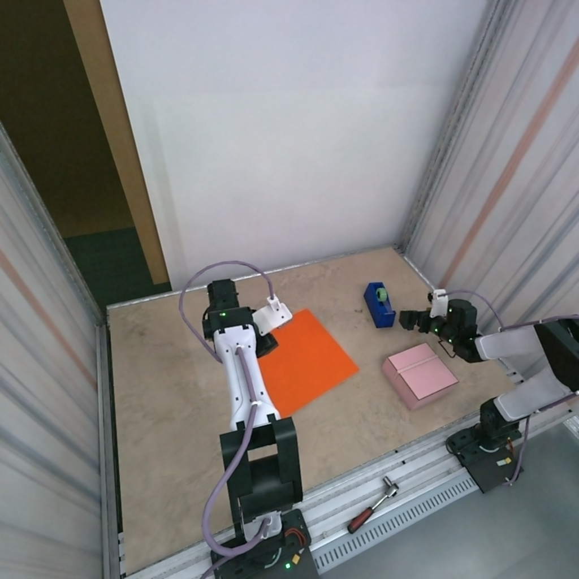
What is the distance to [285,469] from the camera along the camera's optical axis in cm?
40.6

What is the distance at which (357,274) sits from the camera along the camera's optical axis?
1.30m

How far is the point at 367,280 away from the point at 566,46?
2.646 feet

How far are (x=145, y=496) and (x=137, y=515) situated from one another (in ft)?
0.12

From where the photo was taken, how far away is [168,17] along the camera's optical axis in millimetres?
704

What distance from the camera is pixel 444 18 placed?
895 mm

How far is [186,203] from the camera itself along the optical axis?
40.00 inches

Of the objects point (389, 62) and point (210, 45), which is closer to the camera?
point (210, 45)

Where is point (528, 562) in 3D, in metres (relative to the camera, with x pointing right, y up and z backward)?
(0.508, -0.581, -0.715)

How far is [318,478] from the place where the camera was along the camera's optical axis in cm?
79.9

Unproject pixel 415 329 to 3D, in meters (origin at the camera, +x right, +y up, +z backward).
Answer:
(0.422, -0.136, -1.129)

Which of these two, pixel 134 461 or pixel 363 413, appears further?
pixel 363 413

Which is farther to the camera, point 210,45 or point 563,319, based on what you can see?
point 210,45

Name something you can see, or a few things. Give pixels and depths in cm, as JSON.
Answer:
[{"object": "blue tape dispenser", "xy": [375, 299], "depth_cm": 112.7}, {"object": "pink box", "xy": [424, 382], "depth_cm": 91.7}]

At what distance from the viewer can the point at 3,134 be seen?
683 mm

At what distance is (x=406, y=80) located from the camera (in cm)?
98.0

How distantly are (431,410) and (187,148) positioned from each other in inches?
38.53

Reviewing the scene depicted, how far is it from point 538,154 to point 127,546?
1349 millimetres
